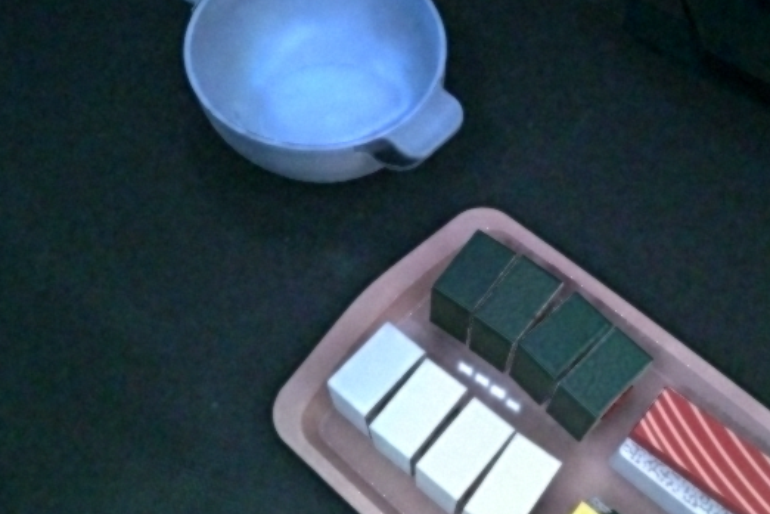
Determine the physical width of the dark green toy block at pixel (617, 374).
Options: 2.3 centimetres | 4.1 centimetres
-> 2.3 centimetres
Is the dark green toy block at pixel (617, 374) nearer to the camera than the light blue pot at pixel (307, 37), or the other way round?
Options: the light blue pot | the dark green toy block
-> the dark green toy block
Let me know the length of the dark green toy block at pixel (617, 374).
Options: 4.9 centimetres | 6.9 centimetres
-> 4.9 centimetres
